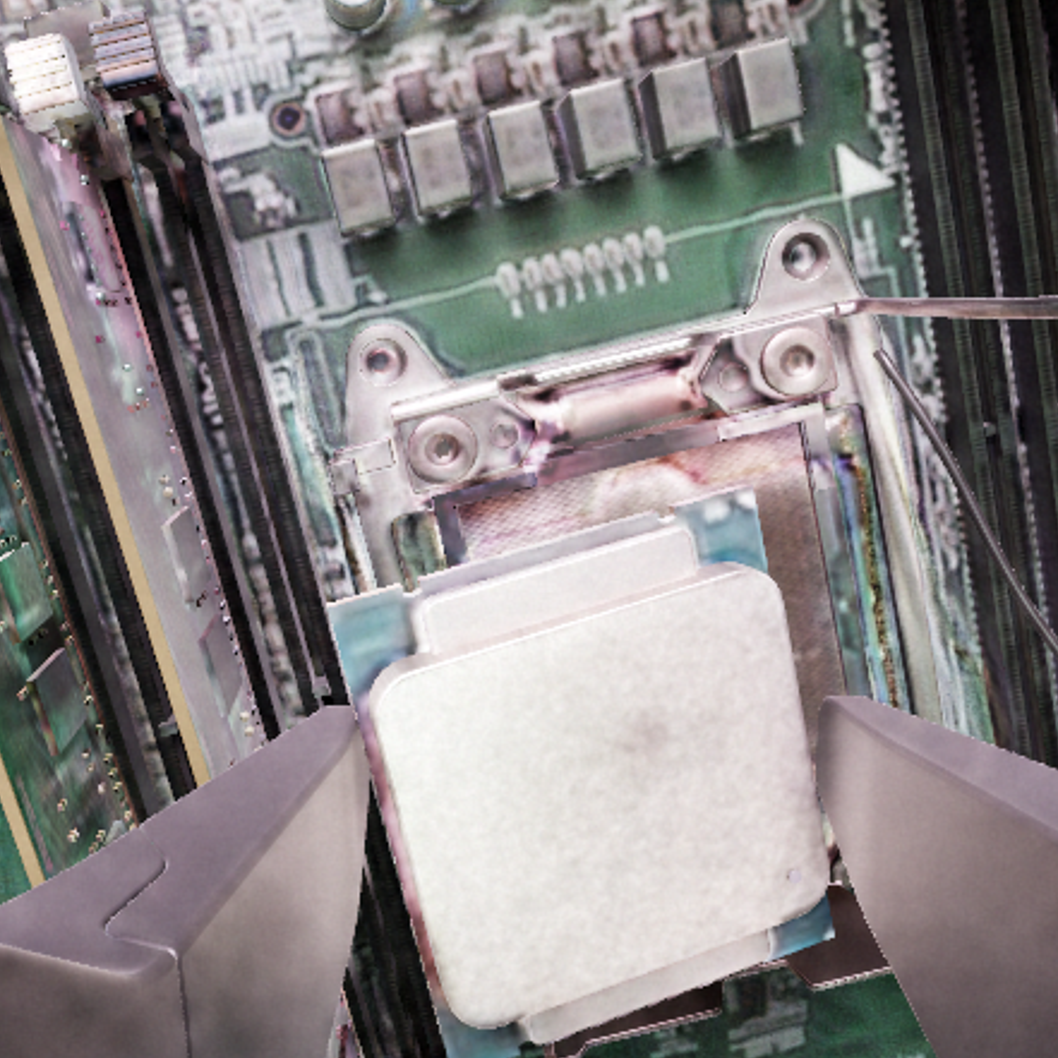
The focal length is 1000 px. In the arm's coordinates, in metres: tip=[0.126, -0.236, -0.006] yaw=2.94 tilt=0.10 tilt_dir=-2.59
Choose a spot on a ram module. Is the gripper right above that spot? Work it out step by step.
Ram module: at (140, 425)
Spot straight below the gripper: (542, 651)
Gap right in the image ≈ -0.048 m
Gap up in the image ≈ 0.035 m
Image right, in the arm's axes = (cos(yaw), sin(yaw)) = (cos(2.94), sin(2.94)) = (-0.980, 0.200)
Image up, in the arm's axes = (-sin(yaw), cos(yaw)) = (-0.200, -0.980)
Move = gap right × image right + gap up × image up = -0.048 × (-0.980, 0.200) + 0.035 × (-0.200, -0.980) = (0.040, -0.044) m
Target = tip + move = (0.126, -0.236) + (0.040, -0.044) = (0.166, -0.280) m
Length of the move = √(0.040² + (-0.044)²) = 0.059 m
Lined up (within 0.02 m)? 0.059 ≥ 0.02, so no
